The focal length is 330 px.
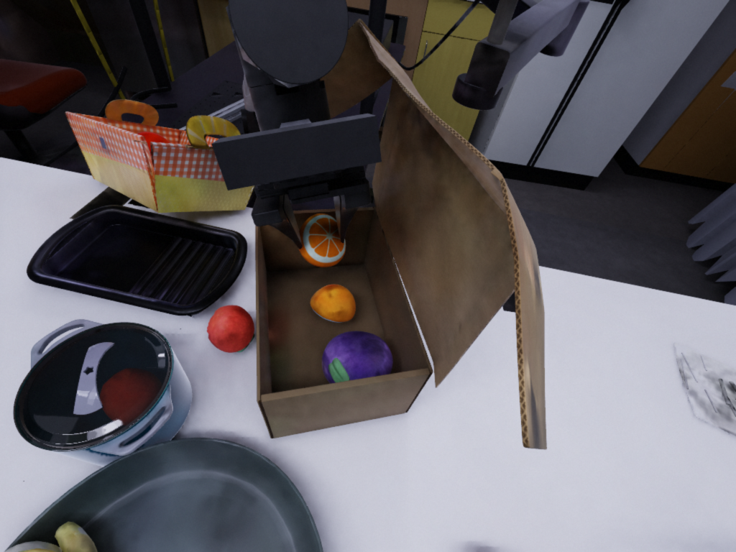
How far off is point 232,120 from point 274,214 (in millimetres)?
707

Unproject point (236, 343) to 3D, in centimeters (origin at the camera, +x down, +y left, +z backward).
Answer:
(7.6, 14.9, -37.6)

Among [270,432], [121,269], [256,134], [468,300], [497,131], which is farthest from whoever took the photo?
[497,131]

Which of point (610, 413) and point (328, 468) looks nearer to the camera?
point (328, 468)

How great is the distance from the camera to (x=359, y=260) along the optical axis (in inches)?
19.92

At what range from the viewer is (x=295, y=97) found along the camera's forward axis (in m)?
0.233

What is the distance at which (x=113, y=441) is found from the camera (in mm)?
258

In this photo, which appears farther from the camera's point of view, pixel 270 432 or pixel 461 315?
pixel 270 432

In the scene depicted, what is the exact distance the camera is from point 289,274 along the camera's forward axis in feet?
1.588

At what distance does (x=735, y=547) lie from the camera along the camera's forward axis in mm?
334

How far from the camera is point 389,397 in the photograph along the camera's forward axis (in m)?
0.322

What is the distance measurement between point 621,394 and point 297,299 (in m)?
0.442

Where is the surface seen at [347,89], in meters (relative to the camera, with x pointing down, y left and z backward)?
(-0.193, 0.021, -0.342)

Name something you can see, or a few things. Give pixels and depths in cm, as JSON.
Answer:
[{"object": "orange toy food", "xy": [338, 302], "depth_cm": 41.1}, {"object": "red checkered box", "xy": [110, 147], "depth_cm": 45.3}, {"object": "pot lid", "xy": [78, 384], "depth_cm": 26.4}, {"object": "cooking pot", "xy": [146, 435], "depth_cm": 26.0}, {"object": "black baking tray", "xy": [113, 270], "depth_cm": 45.2}]

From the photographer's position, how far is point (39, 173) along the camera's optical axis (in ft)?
1.847

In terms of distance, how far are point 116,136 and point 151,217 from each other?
0.111m

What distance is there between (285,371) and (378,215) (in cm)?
22.2

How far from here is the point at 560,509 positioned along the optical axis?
1.103 ft
